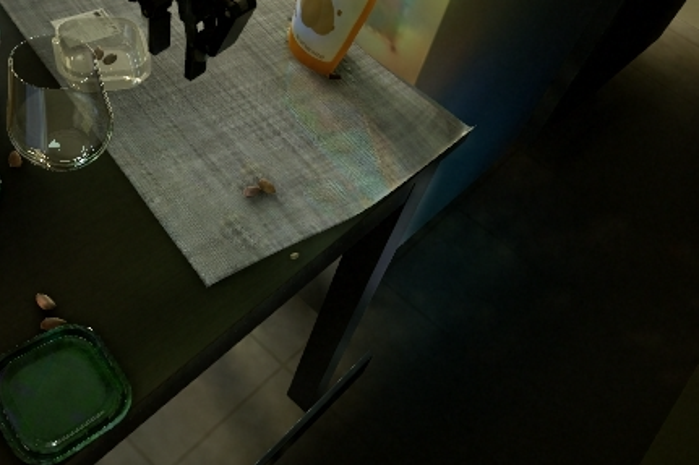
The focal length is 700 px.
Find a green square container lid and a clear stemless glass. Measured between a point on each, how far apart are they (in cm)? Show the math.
Green square container lid: pixel (70, 379), depth ≈ 52.3 cm
Clear stemless glass: pixel (47, 120), depth ≈ 56.9 cm
Difference in the image plane ≈ 20.4 cm
Depth difference = 56.9 − 52.3 = 4.6 cm
Distance = √(difference in the image plane² + depth difference²) = √(20.4² + 4.6²) = 20.9 cm
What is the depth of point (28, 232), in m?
0.596
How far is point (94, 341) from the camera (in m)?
0.546
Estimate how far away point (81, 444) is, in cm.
49.3
